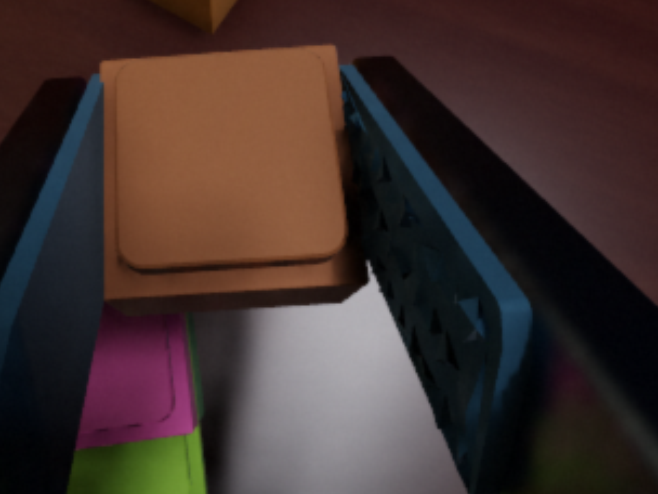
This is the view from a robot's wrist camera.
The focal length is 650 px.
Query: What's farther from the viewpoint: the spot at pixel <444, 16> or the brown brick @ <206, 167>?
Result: spot at pixel <444, 16>
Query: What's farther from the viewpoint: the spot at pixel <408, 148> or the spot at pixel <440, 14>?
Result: spot at pixel <440, 14>
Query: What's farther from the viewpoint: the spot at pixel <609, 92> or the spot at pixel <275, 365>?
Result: spot at pixel <609, 92>
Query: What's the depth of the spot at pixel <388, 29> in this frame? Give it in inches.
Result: 8.4
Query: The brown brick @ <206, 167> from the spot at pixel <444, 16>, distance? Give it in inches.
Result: 6.6
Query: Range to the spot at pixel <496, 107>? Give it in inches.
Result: 8.4
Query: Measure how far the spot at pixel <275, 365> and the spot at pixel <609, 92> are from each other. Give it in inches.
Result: 5.3
